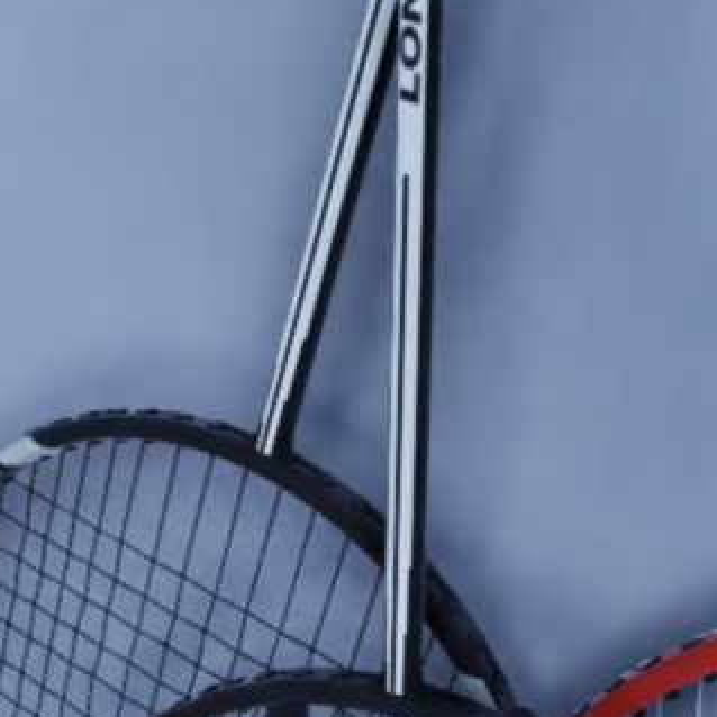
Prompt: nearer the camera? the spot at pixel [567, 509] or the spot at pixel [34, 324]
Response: the spot at pixel [567, 509]

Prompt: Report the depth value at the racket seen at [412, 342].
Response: about 6.5 inches

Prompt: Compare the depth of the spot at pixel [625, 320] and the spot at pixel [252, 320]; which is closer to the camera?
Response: the spot at pixel [625, 320]

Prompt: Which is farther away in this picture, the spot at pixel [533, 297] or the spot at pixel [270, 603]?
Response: the spot at pixel [270, 603]

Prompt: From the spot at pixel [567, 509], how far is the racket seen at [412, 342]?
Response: about 2.0 inches

